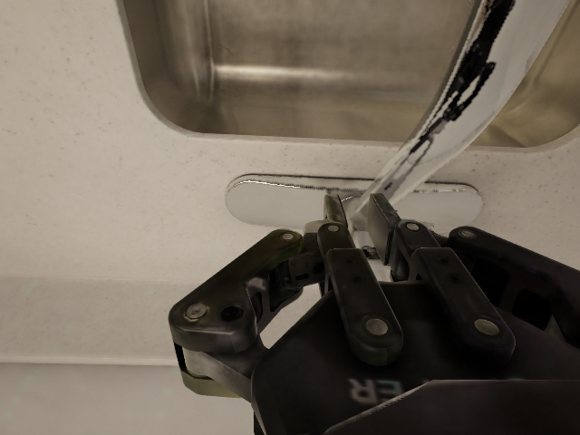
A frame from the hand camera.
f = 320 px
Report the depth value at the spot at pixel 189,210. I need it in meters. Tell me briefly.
The depth is 0.335 m.
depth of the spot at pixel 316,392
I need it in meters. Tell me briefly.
The spot at pixel 316,392 sits about 0.068 m away.
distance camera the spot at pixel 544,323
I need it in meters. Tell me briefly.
I'd estimate 0.107 m.
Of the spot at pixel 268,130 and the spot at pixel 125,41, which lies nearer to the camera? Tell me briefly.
That's the spot at pixel 125,41.
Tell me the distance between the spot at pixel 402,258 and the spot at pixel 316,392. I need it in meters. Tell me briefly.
Close to 0.076 m.
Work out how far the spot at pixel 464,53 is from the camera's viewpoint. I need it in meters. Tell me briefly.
Its depth is about 0.105 m.
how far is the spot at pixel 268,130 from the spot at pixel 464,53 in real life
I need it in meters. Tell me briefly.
Just about 0.235 m.
